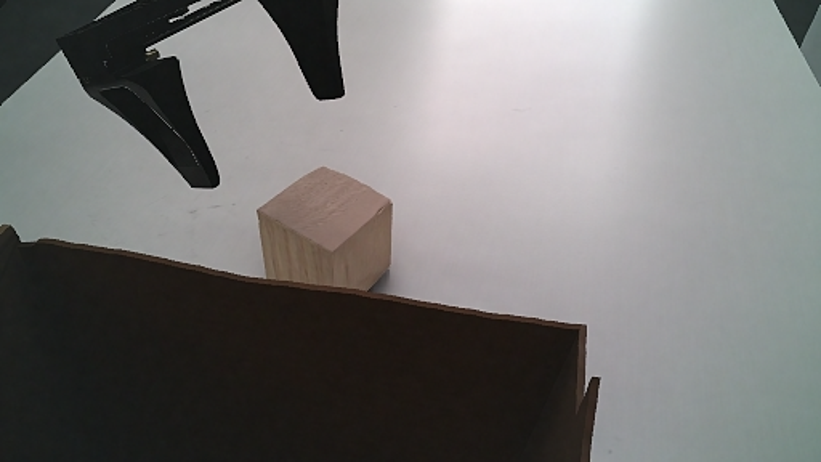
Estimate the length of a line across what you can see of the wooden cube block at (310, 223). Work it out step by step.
True size ~ 8.1 cm
Edge pixels: (258, 217), (391, 234)
Size in pixels = sqrt((391 - 258)**2 + (234 - 217)**2) = 134 px
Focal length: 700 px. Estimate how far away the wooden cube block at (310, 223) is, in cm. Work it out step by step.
Distance = focal length * true size / size in pixels = 700 * 8.1 / 134 = 42.3 cm
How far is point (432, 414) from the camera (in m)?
0.185
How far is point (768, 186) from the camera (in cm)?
54.3
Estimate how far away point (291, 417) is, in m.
0.195
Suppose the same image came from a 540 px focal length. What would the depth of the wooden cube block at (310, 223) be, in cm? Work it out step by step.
Distance = focal length * true size / size in pixels = 540 * 8.1 / 134 = 32.6 cm
